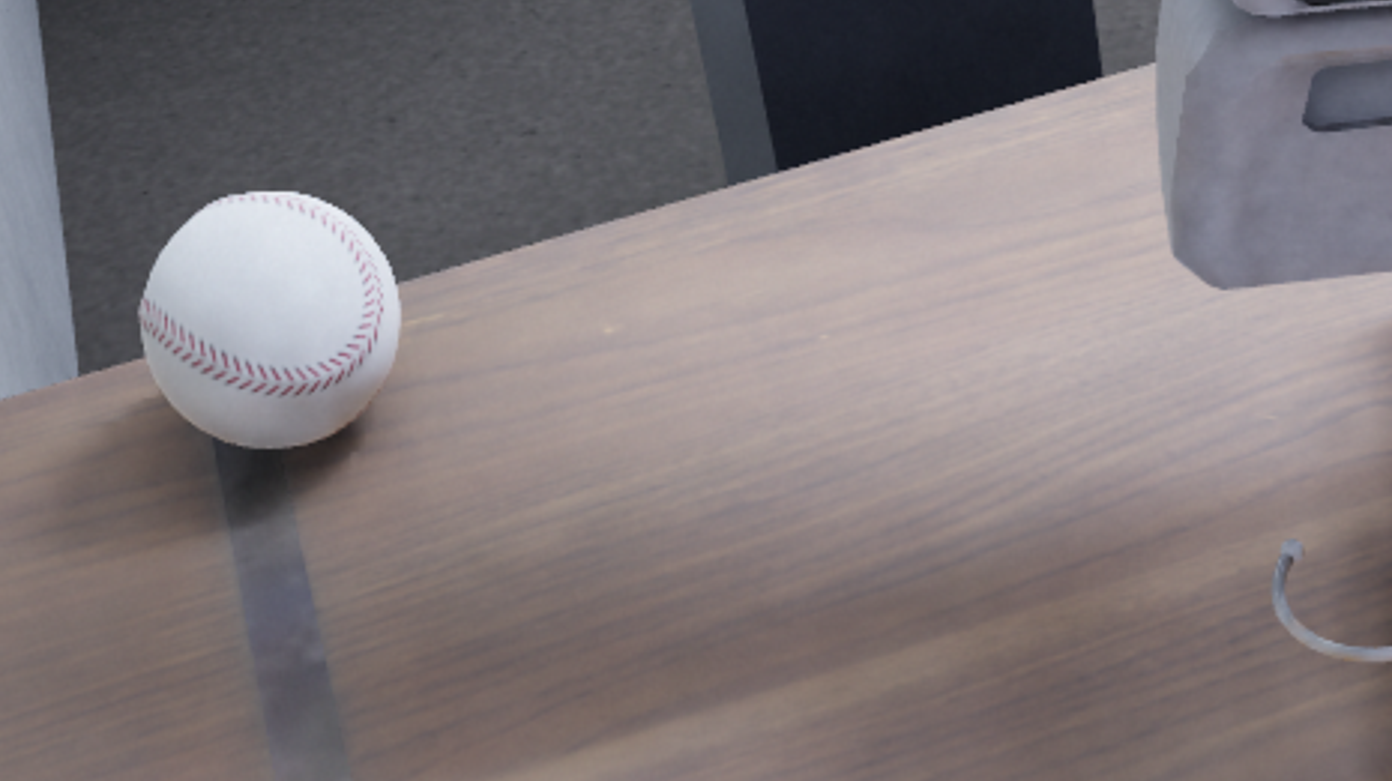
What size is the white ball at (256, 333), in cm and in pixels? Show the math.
Real size: about 7.1 cm
Opposite edges: (179, 411), (363, 227)
Size in pixels = sqrt((363 - 179)^2 + (411 - 227)^2) = 260 px
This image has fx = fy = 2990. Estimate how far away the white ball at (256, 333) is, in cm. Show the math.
Depth = focal length * real size / size in pixels = 2990 * 7.1 / 260 = 81.7 cm
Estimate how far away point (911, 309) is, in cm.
85.7
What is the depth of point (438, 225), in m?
2.48
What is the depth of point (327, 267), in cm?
81.7
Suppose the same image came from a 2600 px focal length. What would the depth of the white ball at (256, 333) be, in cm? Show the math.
Depth = focal length * real size / size in pixels = 2600 * 7.1 / 260 = 71.0 cm
